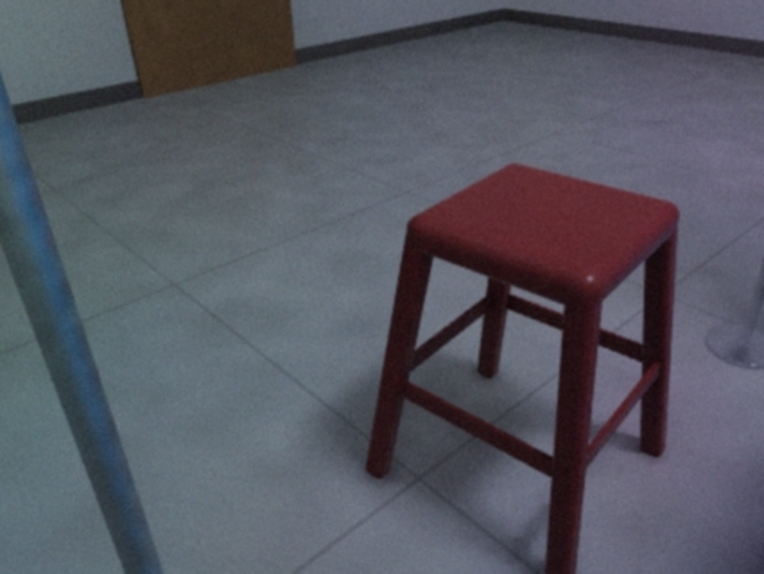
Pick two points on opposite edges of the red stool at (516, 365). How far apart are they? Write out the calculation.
Physical size ≈ 44.9 cm
Opposite edges: (387, 343), (668, 392)
Size in the image = √((668 - 387)² + (392 - 343)²) = 285 px
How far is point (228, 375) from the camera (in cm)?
129.7
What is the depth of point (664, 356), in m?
0.97
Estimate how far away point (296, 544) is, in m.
0.96
